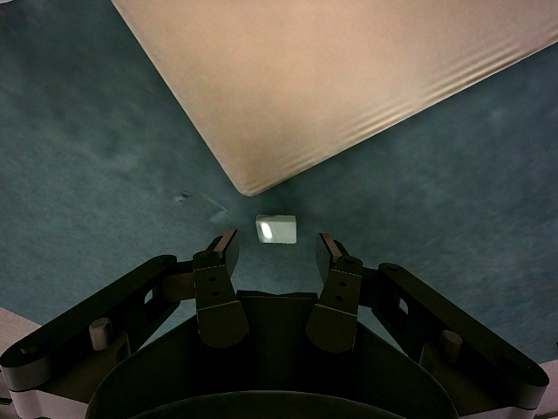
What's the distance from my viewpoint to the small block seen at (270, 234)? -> 16.3 centimeters
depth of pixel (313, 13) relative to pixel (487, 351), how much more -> 3.7 centimeters
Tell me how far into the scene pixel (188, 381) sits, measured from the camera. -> 5.1 centimeters
